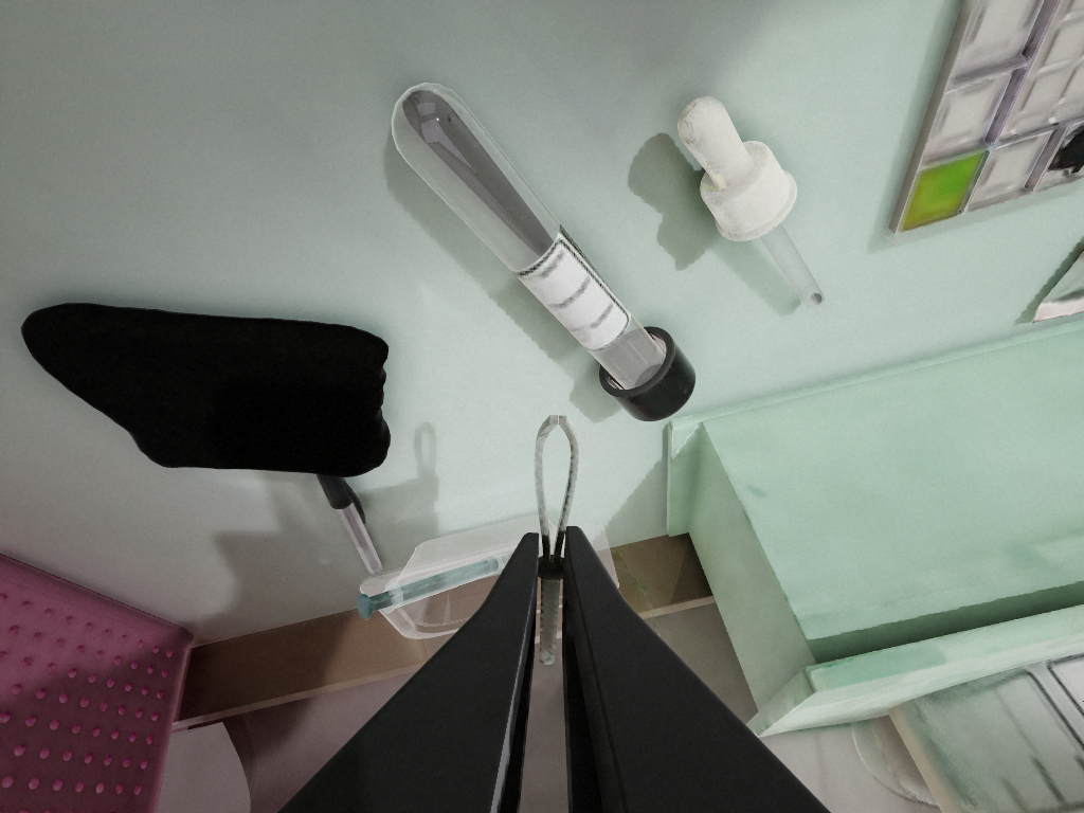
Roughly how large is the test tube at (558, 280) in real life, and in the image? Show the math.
Real size ≈ 11.3 cm
Edges: (403, 93), (644, 383)
Size in pixels = √((644 − 403)² + (383 − 93)²) = 377 px
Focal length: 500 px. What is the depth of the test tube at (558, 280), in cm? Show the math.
Distance from the camera = focal length × real size ÷ size in pixels = 500 × 11.3 ÷ 377 = 15.0 cm
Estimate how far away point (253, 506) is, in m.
0.24
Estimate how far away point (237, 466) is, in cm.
18.1
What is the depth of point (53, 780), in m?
0.23
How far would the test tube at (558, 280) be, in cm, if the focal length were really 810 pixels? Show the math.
Distance from the camera = focal length × real size ÷ size in pixels = 810 × 11.3 ÷ 377 = 24.3 cm
